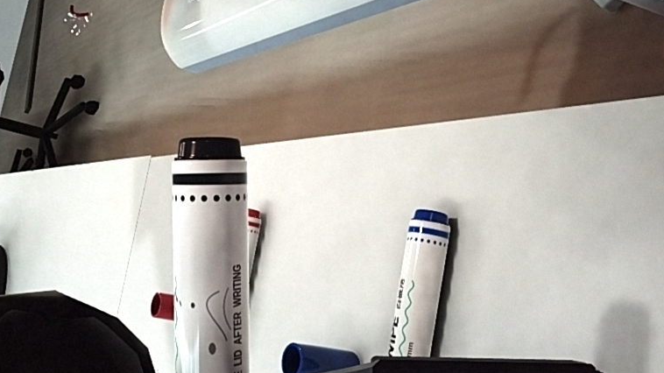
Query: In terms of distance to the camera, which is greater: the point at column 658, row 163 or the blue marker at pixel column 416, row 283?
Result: the blue marker at pixel column 416, row 283
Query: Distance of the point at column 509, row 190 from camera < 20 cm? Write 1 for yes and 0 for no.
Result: 0
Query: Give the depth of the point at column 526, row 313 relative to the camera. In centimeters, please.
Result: roughly 25.3 cm
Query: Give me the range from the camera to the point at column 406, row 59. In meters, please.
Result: roughly 1.546 m
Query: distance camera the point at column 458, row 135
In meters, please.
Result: roughly 0.296 m
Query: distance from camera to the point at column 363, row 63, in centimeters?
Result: roughly 166.6 cm
